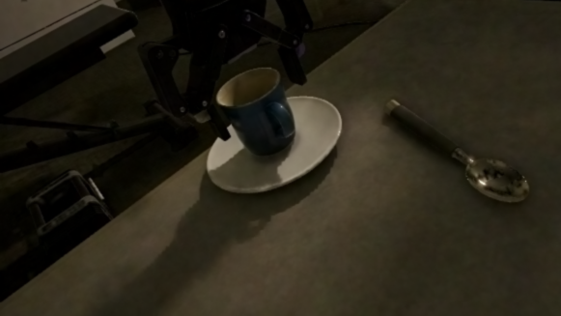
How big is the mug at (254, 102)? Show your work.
Physical span ~ 8.6 cm
Edge pixels: (240, 73), (279, 151)
Span in pixels = sqrt((279 - 240)**2 + (151 - 73)**2) = 87 px
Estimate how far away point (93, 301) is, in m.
0.338
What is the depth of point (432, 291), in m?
0.256
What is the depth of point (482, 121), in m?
0.361
